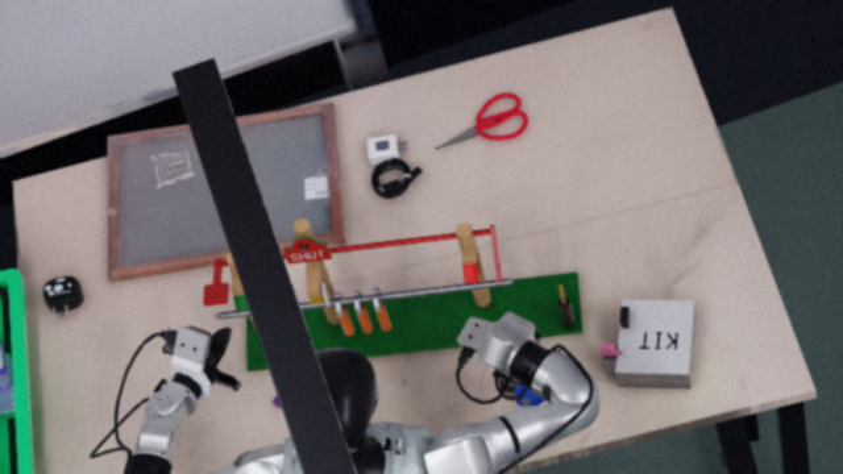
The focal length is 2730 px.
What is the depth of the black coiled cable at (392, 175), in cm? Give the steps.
Physical span ≈ 7.0 cm
Edge pixels: (377, 194), (405, 162)
Span in pixels = √((405 − 377)² + (194 − 162)²) = 43 px
Distance = focal length × physical span ÷ span in pixels = 2730 × 7.0 ÷ 43 = 444.4 cm
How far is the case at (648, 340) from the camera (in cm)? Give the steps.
Physical span ≈ 13.5 cm
Edge pixels: (647, 388), (649, 300)
Span in pixels = √((649 − 647)² + (388 − 300)²) = 88 px
Distance = focal length × physical span ÷ span in pixels = 2730 × 13.5 ÷ 88 = 418.8 cm
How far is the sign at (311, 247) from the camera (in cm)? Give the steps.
Physical span ≈ 6.9 cm
Edge pixels: (283, 251), (329, 246)
Span in pixels = √((329 − 283)² + (251 − 246)²) = 46 px
Distance = focal length × physical span ÷ span in pixels = 2730 × 6.9 ÷ 46 = 409.5 cm
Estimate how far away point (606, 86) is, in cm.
443.5
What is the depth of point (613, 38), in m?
4.48
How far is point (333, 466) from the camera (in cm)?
273.1
